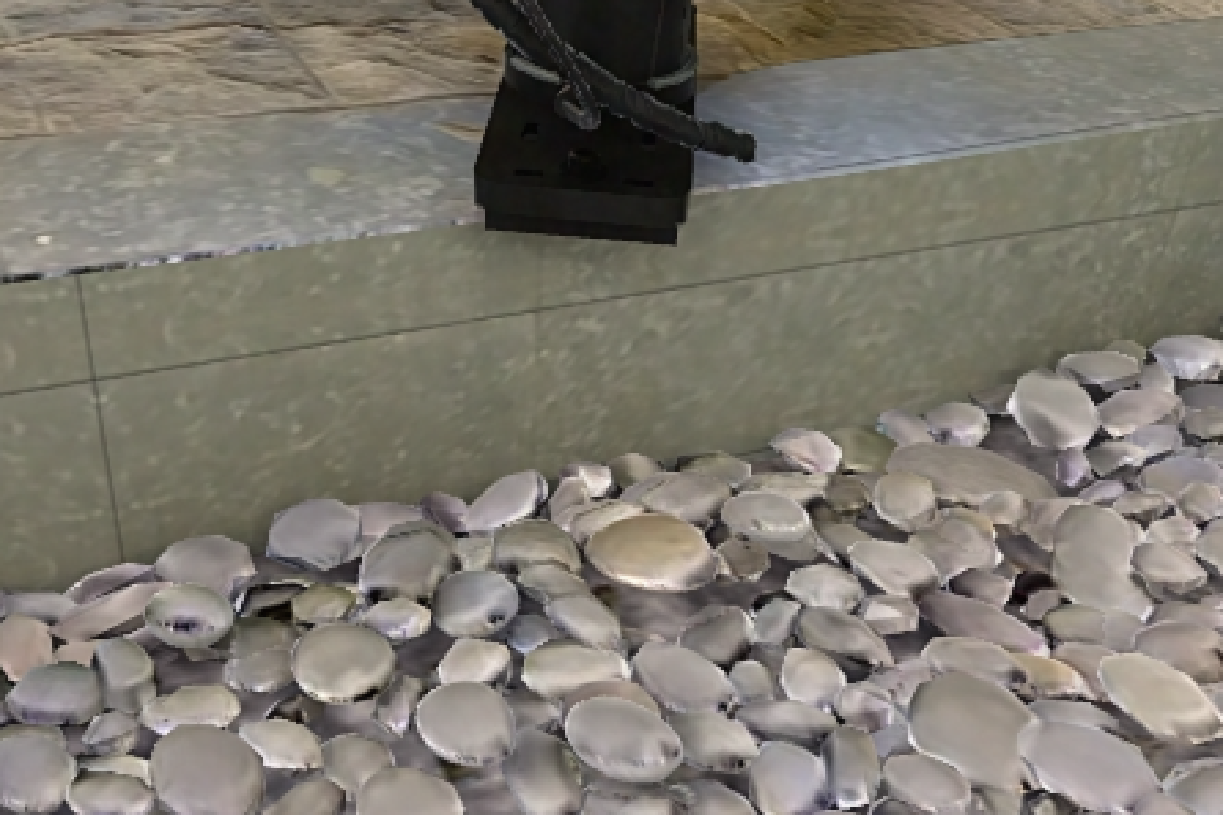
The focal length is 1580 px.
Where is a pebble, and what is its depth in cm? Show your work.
Pixel: (596, 734)
Endpoints: (570, 712), (676, 766)
Size in the image = sqrt((676 - 570)**2 + (766 - 712)**2) = 119 px
Real size ~ 3.7 cm
Distance from the camera = focal length * real size / size in the image = 1580 * 3.7 / 119 = 49.1 cm
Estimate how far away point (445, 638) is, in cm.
53.6
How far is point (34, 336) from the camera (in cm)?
47.8
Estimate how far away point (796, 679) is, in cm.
52.0
